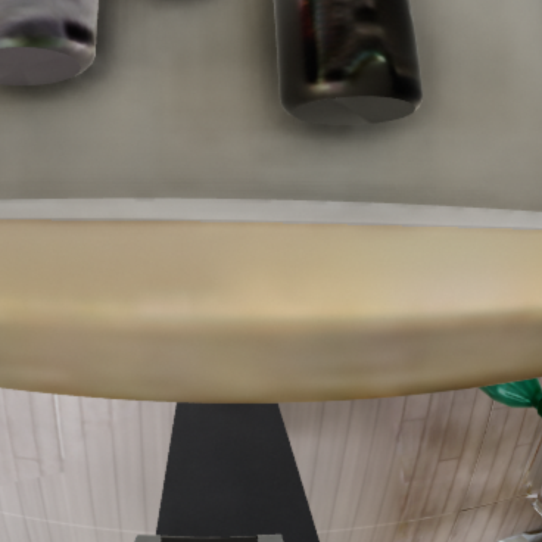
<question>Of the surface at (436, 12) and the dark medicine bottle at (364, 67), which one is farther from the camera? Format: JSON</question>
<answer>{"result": "surface at (436, 12)"}</answer>
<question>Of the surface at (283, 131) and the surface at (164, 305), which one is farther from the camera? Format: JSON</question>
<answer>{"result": "surface at (283, 131)"}</answer>
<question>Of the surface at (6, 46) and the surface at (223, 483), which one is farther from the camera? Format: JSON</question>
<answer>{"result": "surface at (223, 483)"}</answer>
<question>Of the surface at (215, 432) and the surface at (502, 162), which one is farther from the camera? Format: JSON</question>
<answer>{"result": "surface at (215, 432)"}</answer>
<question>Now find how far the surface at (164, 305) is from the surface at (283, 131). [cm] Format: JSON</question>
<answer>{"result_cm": 12.9}</answer>
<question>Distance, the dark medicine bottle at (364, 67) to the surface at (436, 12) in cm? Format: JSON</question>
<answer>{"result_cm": 7.8}</answer>
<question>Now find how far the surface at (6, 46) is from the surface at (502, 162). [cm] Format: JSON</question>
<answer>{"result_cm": 18.4}</answer>
